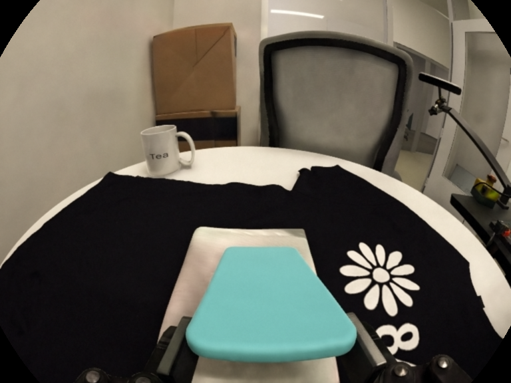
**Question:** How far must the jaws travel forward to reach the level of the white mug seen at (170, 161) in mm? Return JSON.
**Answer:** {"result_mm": 321}

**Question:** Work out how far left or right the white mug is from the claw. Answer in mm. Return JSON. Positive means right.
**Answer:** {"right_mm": -188}

